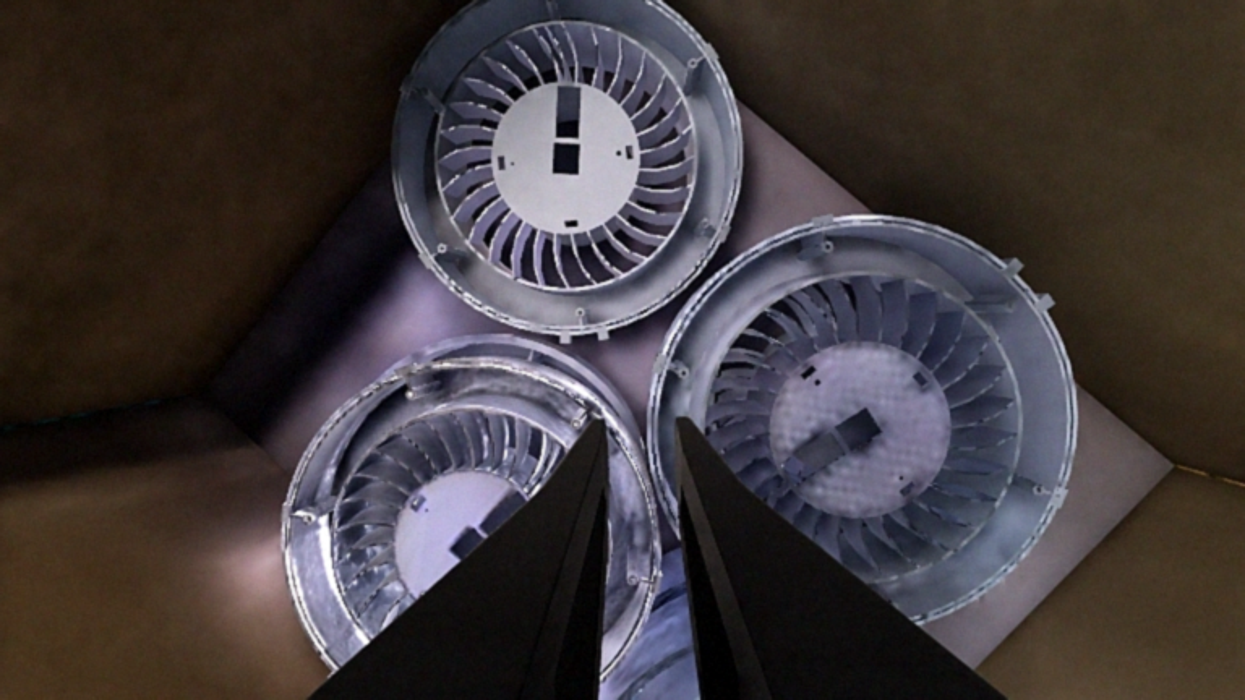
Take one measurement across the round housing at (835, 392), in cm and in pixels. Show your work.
True size ≈ 16.0 cm
Endpoints: (666, 332), (1069, 475)
Size in pixels = √((1069 − 666)² + (475 − 332)²) = 428 px
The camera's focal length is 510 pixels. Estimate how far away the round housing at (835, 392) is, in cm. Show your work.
Depth = focal length × true size ÷ size in pixels = 510 × 16.0 ÷ 428 = 19.1 cm
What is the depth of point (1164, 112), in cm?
12.7
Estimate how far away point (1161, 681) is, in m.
0.222
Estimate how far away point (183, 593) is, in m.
0.203
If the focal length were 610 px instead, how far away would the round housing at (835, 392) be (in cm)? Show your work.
Depth = focal length × true size ÷ size in pixels = 610 × 16.0 ÷ 428 = 22.8 cm
